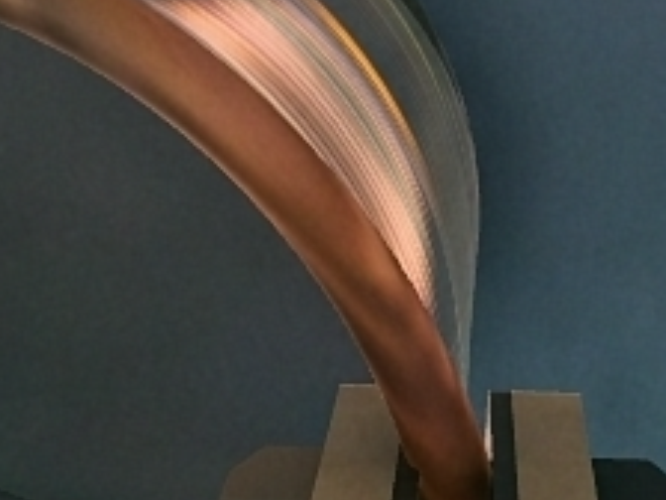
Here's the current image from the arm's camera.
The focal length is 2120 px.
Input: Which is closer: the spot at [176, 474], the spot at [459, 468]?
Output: spot at [459, 468]
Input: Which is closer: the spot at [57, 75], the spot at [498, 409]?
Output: spot at [498, 409]
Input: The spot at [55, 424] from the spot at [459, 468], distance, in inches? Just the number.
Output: 4.4
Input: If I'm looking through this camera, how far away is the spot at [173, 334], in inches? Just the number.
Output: 9.4
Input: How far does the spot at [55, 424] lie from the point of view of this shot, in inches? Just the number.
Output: 9.6
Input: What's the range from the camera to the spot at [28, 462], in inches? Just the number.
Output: 9.6
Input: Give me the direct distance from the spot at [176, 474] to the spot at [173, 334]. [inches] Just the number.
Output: 0.7
